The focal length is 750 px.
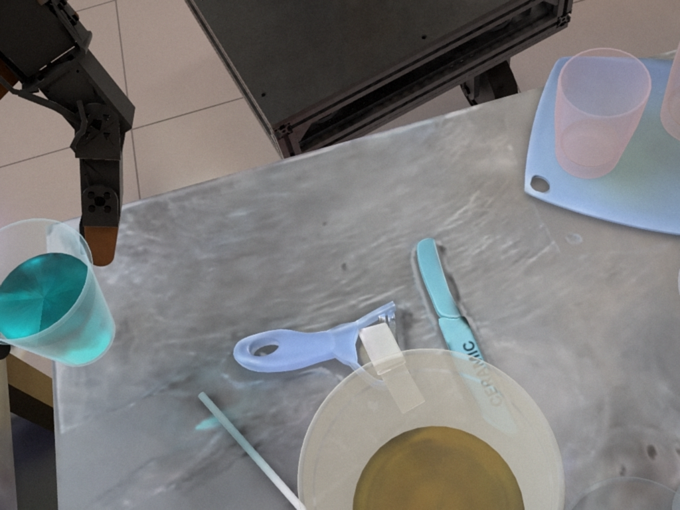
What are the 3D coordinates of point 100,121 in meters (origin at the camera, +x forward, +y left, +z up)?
(0.392, 0.125, 0.069)

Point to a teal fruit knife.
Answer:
[433,274]

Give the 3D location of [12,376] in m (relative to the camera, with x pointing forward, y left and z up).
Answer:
(0.673, 0.293, -0.109)

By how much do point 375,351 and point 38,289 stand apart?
0.197 meters

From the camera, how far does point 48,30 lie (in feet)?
1.218

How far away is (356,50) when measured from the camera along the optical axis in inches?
44.84

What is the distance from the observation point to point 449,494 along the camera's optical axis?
49.4cm

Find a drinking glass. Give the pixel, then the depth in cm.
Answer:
(601,99), 58.0 cm

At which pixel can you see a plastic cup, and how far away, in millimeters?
[62,277], 436 millimeters

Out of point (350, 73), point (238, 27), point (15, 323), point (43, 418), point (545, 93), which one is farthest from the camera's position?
point (238, 27)

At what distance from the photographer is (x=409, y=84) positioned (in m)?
1.214

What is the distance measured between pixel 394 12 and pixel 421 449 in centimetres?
82.7

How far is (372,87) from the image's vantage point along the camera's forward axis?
1142 mm

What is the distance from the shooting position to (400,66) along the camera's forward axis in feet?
3.725

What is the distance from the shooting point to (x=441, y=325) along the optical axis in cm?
55.1

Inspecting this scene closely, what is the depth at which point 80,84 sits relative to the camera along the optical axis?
1.255 ft

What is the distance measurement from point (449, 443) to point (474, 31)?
0.814 metres

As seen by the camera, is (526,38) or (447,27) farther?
(526,38)

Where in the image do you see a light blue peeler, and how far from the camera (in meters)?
(342, 341), 0.549 meters

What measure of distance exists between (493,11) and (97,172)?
0.875 meters

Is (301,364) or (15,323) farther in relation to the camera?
(301,364)
